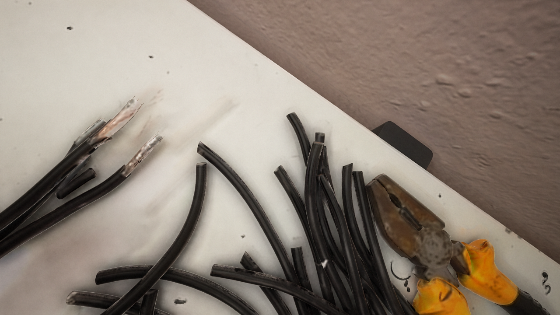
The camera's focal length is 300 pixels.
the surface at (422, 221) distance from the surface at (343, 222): 43 mm
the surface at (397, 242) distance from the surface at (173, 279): 104 mm
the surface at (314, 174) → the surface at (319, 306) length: 58 mm
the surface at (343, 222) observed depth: 137 mm
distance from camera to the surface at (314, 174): 140 mm
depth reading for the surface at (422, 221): 148 mm
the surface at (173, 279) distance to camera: 128 mm
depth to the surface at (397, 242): 144 mm
